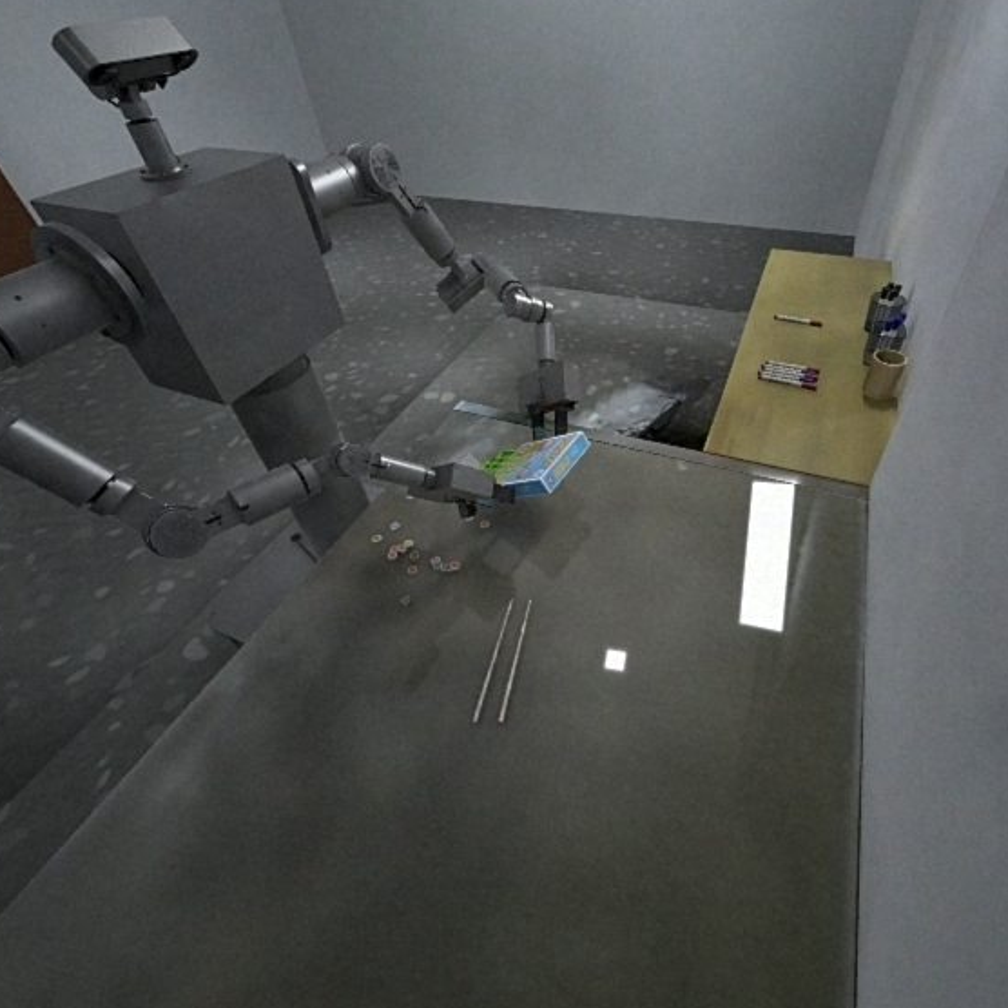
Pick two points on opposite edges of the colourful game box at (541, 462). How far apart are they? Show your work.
True size ~ 16.2 cm
Opposite edges: (515, 489), (571, 433)
Apparent size = sqrt((571 - 515)**2 + (489 - 433)**2) = 79 px
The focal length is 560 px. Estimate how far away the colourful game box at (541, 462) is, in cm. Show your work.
Distance from the camera = focal length * true size / apparent size = 560 * 16.2 / 79 = 114.8 cm
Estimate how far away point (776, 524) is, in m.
1.108
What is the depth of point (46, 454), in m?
0.703
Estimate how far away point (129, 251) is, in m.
0.723
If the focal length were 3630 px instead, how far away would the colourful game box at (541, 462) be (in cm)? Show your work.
Distance from the camera = focal length * true size / apparent size = 3630 * 16.2 / 79 = 744.4 cm
